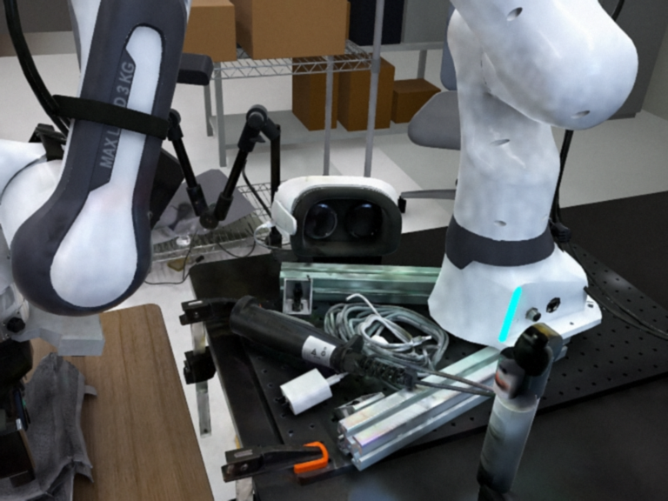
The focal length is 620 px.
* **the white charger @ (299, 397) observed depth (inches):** 27.2
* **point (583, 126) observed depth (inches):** 22.6
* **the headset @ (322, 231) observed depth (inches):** 35.0
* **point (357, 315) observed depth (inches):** 32.9
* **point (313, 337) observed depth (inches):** 29.3
